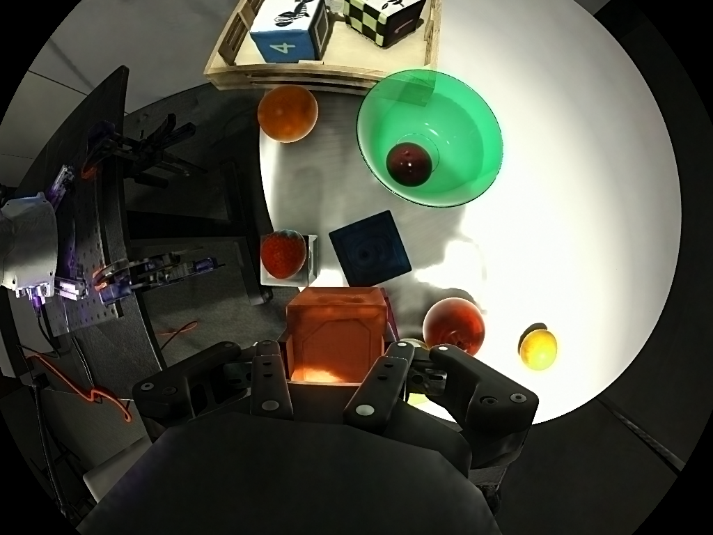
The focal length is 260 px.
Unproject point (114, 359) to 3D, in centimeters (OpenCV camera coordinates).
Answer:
(-41.2, 15.6, 29.6)

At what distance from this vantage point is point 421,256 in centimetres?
32.3

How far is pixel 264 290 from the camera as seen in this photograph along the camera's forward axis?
1036mm

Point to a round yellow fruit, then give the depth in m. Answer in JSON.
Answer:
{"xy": [533, 346], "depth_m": 0.297}

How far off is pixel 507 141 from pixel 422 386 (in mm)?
352

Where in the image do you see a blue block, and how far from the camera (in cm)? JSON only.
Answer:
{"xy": [366, 249], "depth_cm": 21.7}

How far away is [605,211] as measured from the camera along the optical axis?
1.010 feet

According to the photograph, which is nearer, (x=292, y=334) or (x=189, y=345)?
(x=292, y=334)

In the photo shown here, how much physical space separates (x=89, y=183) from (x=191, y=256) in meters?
0.90

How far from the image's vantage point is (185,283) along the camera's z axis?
1.10 meters

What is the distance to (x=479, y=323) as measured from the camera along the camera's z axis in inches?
10.26

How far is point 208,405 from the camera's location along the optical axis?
0.292 feet

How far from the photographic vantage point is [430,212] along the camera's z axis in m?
0.32

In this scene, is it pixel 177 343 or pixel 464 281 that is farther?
pixel 177 343

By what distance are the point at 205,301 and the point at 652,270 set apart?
5.198 ft

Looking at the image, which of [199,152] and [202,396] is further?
[199,152]

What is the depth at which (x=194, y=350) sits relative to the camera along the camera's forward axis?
1140 millimetres

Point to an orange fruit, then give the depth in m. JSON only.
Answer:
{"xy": [294, 118], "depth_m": 0.246}

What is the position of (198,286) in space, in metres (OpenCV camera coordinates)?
(-0.747, 0.091, 1.097)

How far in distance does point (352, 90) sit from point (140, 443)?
1.37m
